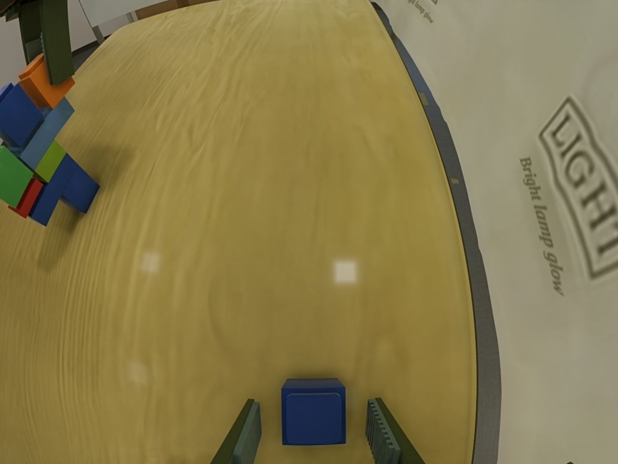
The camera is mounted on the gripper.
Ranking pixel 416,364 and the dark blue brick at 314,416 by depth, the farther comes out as pixel 416,364.
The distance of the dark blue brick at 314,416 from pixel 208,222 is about 153 mm.
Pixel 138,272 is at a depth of 179 mm.
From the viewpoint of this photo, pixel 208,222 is 196 mm away.
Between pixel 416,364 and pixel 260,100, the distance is 273 mm.
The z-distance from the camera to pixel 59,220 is 197 mm.
